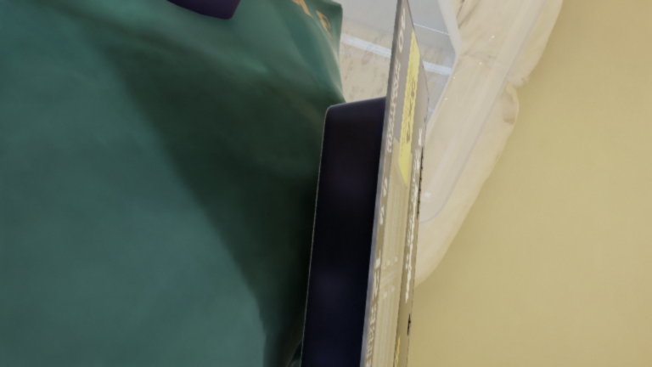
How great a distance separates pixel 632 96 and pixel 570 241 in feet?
1.63

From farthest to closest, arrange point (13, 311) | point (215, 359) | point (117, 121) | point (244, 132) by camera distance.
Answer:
point (244, 132) > point (117, 121) > point (215, 359) > point (13, 311)

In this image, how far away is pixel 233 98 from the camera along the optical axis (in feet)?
0.62

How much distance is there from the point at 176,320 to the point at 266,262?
0.04 meters

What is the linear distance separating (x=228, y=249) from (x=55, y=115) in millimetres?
50

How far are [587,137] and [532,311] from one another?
1.978 ft

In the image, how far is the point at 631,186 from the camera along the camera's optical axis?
6.067 ft

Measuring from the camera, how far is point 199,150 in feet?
0.52

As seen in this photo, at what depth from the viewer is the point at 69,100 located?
0.14m

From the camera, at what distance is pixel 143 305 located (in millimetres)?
114

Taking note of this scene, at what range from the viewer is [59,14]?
15.6cm

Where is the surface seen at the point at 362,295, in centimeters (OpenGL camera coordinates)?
(0.9, -2.8, -14.5)

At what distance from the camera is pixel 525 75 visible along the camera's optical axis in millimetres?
1705

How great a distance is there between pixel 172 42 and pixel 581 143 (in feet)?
6.28

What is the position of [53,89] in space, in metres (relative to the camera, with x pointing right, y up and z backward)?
(-0.063, 0.022, -0.136)

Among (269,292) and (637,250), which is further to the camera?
(637,250)

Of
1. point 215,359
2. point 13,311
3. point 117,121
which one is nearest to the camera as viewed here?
point 13,311

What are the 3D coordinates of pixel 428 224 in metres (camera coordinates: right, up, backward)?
(0.279, -0.112, -1.600)

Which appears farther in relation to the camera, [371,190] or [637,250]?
[637,250]

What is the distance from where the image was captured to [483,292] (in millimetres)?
2024

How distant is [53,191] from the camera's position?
11.9 cm

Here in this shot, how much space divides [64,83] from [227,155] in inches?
1.79

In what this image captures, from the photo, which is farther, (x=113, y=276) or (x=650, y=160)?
(x=650, y=160)
